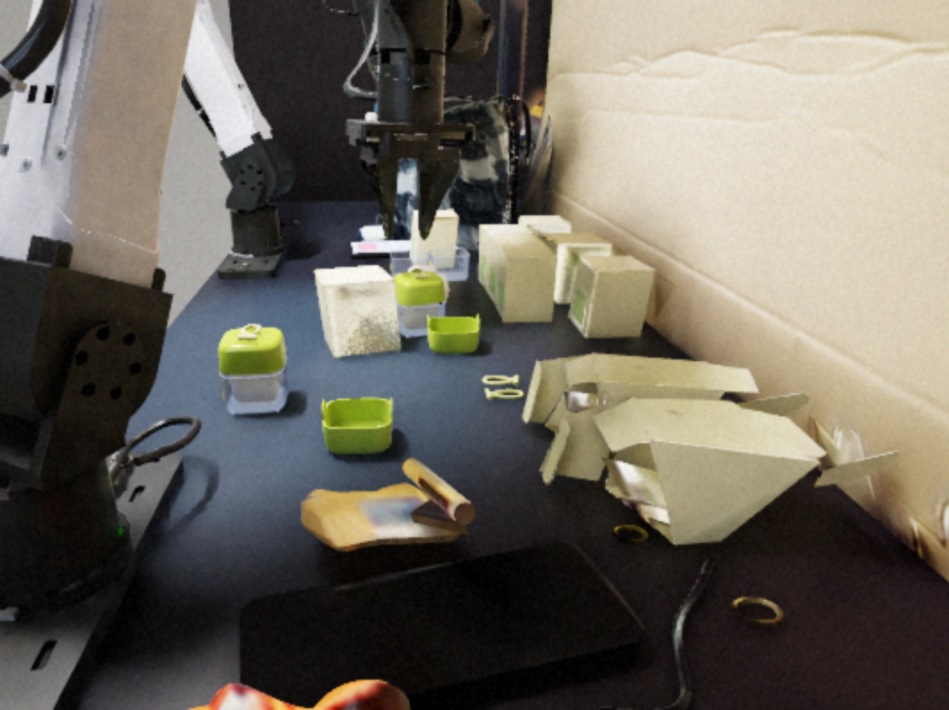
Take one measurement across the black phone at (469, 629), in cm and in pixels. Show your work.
Real size: about 16.5 cm
Edges: (240, 671), (626, 601)
Size in pixels = sqrt((626 - 240)^2 + (671 - 601)^2) = 392 px
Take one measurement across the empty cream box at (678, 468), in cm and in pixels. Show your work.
Real size: about 8.1 cm
Edges: (652, 526), (710, 400)
Size in pixels = sqrt((710 - 652)^2 + (526 - 400)^2) = 139 px
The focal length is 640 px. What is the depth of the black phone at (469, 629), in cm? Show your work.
Depth = focal length * real size / size in pixels = 640 * 16.5 / 392 = 26.9 cm
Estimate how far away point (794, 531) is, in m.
0.342
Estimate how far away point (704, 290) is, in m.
0.528
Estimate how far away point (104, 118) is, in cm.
26.1
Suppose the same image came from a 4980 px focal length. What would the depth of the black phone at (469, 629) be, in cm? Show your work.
Depth = focal length * real size / size in pixels = 4980 * 16.5 / 392 = 209.6 cm
